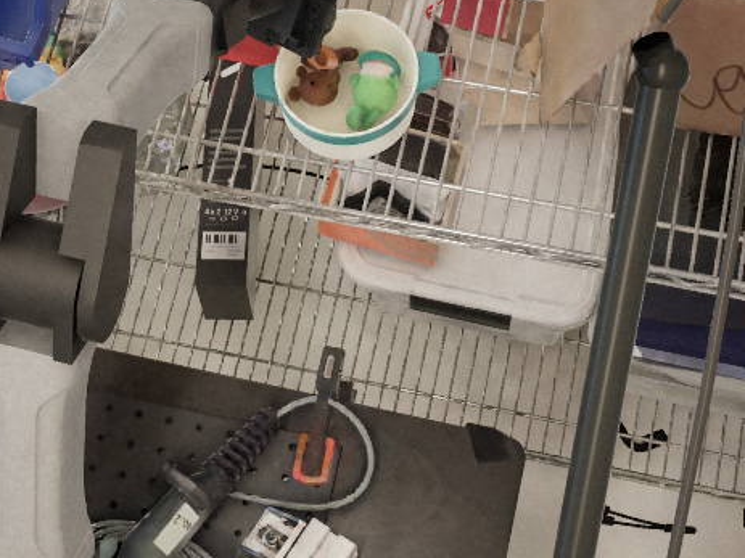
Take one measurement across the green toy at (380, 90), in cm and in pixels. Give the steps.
True size ≈ 3.9 cm
Edge pixels: (352, 89), (397, 92)
Size in pixels = √((397 - 352)² + (92 - 89)²) = 45 px
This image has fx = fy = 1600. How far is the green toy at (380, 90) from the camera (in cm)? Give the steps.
Distance = focal length · true size / size in pixels = 1600 · 3.9 / 45 = 138.7 cm
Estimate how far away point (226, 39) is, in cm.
107.7
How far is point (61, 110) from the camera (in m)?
0.911
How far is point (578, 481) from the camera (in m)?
0.732
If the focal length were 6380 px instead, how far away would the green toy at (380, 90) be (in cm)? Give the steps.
Distance = focal length · true size / size in pixels = 6380 · 3.9 / 45 = 552.9 cm
